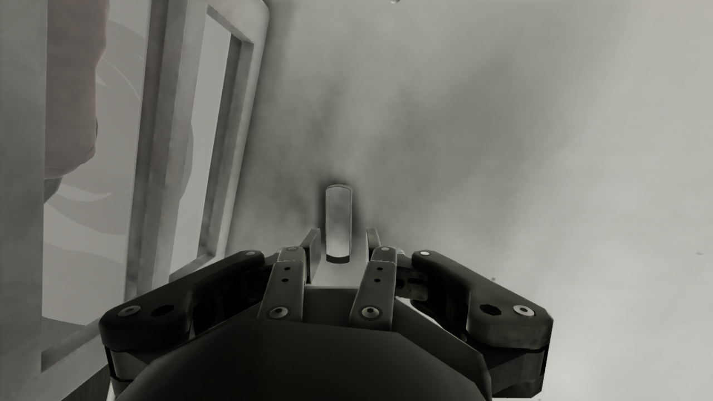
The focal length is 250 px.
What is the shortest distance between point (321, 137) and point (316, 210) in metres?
0.051

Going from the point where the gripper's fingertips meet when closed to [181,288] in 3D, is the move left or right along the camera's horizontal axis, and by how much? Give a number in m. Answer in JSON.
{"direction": "left", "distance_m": 0.053}

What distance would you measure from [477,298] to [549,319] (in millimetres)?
19

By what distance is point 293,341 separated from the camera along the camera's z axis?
0.034 m

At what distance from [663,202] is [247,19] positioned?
0.274 metres

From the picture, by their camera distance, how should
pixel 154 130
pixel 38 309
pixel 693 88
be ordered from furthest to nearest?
pixel 693 88 → pixel 154 130 → pixel 38 309

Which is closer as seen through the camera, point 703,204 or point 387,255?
point 387,255

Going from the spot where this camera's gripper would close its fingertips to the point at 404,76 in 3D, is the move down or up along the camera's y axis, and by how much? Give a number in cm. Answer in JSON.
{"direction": "up", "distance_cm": 10.7}

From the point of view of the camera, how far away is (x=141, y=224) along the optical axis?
0.124 metres

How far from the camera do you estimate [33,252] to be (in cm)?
7.4

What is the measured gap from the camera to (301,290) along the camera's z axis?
0.083 m

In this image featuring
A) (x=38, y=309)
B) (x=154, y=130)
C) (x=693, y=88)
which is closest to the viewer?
(x=38, y=309)

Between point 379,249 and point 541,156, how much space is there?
0.124 meters

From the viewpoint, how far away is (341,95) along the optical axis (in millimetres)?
163

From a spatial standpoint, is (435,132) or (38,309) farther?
(435,132)

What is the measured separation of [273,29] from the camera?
159mm

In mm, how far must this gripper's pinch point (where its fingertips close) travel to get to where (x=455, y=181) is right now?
86

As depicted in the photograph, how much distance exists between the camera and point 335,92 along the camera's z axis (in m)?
0.163

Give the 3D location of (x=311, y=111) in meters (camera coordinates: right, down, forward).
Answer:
(-0.030, -0.059, 0.167)

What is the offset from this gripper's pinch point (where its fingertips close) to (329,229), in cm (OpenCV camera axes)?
(-1.0, -0.9, 0.0)

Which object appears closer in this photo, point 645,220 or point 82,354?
point 82,354

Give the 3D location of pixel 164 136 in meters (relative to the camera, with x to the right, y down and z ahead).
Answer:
(-0.084, -0.028, 0.111)

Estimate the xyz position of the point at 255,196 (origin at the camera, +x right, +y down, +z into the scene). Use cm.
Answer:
(-7.3, -0.3, 18.2)

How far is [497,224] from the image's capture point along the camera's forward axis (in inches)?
6.76

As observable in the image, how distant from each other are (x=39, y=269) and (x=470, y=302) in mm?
134

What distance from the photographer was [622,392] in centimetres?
18.9

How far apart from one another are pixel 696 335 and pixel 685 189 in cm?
10.7
